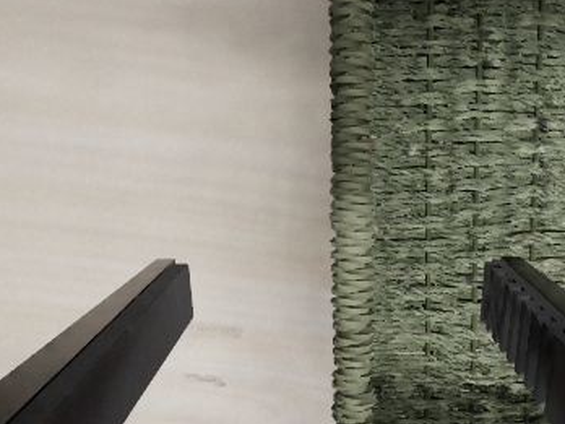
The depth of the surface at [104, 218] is 24.9 cm.
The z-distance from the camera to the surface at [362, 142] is 11.5 cm.
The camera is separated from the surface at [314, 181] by 23.8 cm.
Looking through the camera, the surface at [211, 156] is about 24.3 cm away.
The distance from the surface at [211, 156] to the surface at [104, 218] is 5.8 cm.
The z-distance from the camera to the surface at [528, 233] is 22.8 cm.
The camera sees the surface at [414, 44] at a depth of 22.2 cm.
